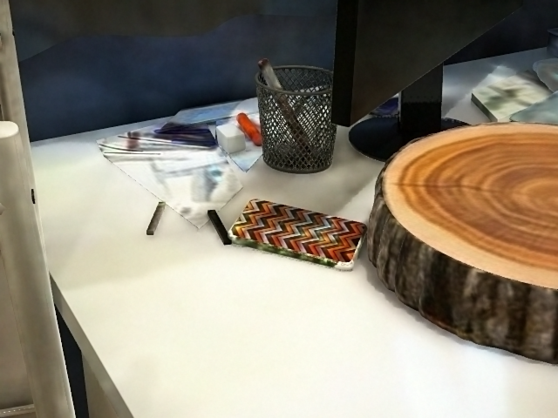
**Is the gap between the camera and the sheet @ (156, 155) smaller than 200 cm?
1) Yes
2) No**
1)

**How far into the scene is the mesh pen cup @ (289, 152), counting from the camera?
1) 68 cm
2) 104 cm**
2)

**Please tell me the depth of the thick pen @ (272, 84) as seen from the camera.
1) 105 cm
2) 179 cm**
1)

